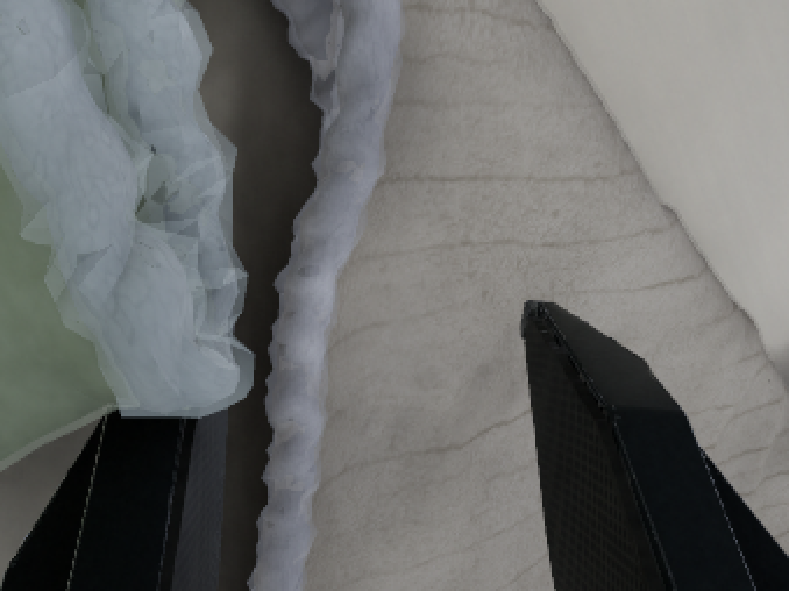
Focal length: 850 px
**Tell me if the tool tip is pointed at pixel (252, 303) with no more than 5.1 centimetres of miss. Reply YES or NO.**
YES

**Measured only along the gripper's pointing direction, how far away from the fingertips is pixel (252, 303)? Round it. Write numbers in words.**
two centimetres

